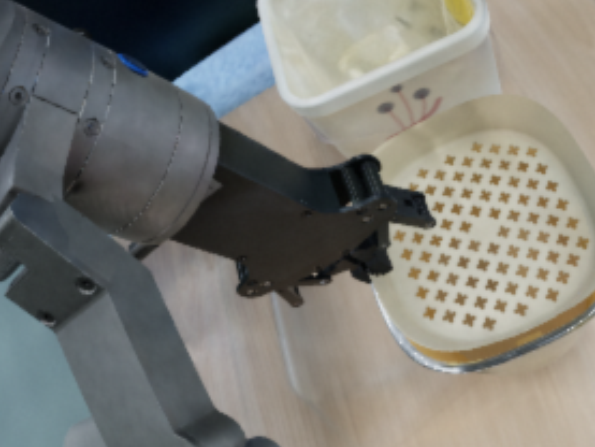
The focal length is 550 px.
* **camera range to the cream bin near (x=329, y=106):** 14.4 inches
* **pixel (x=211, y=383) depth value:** 19.6 inches
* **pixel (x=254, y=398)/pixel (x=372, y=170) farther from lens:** pixel (x=254, y=398)
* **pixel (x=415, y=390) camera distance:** 16.0 inches
